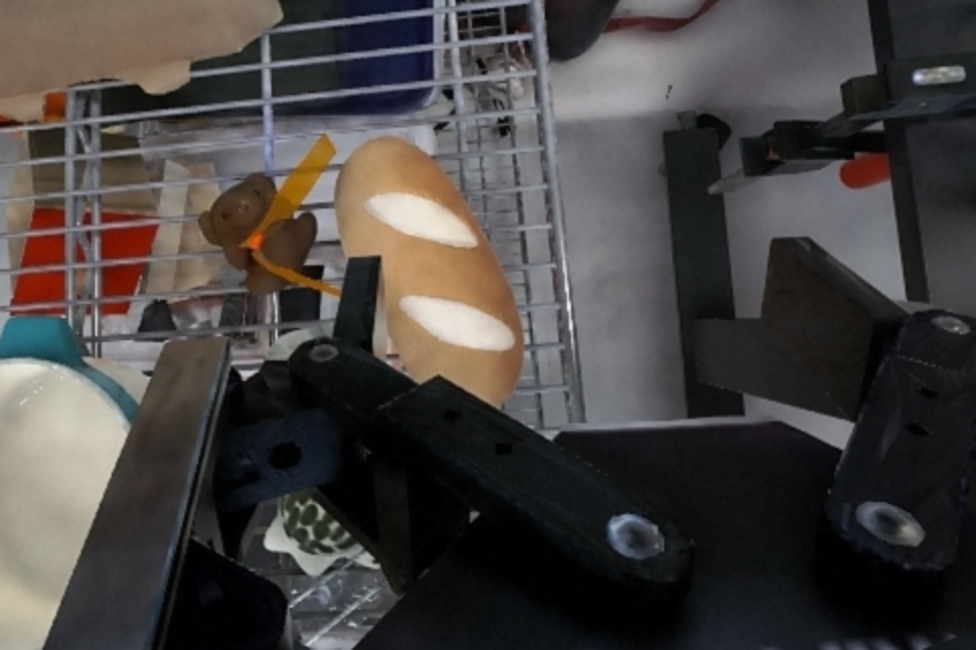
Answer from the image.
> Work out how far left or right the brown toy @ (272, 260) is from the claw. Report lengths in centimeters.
For the brown toy @ (272, 260): 10.6 centimetres left.
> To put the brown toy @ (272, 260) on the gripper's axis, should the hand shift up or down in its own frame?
Shift down.
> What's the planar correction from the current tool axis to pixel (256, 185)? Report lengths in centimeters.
Move 11.6 centimetres left and 4.1 centimetres down.
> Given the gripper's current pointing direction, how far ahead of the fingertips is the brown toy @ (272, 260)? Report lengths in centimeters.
It's 15.9 centimetres.
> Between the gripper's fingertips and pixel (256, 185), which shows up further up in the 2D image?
Pixel (256, 185) is further up in the 2D image.
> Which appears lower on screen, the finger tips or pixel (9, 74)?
In the shot, the finger tips appear lower than pixel (9, 74).
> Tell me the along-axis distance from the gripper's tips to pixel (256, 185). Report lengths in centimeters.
Approx. 18.3 centimetres.
